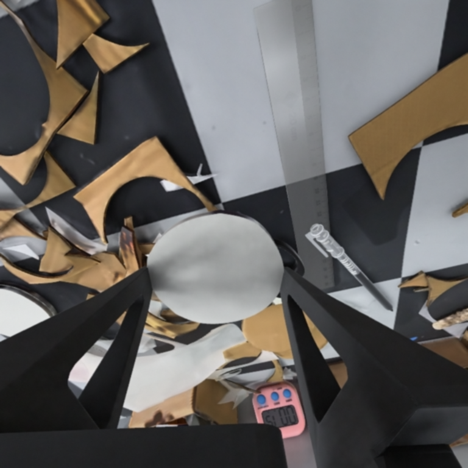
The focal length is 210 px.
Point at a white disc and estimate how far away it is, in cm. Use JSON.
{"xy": [223, 261], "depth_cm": 10.8}
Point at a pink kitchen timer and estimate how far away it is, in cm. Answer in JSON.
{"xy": [282, 400], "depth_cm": 29.7}
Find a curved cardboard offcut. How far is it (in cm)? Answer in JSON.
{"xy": [67, 100], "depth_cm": 12.2}
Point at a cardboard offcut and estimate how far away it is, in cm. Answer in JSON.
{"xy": [139, 163], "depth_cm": 14.0}
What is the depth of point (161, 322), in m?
0.215
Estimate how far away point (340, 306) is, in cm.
7.3
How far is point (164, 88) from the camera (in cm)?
12.4
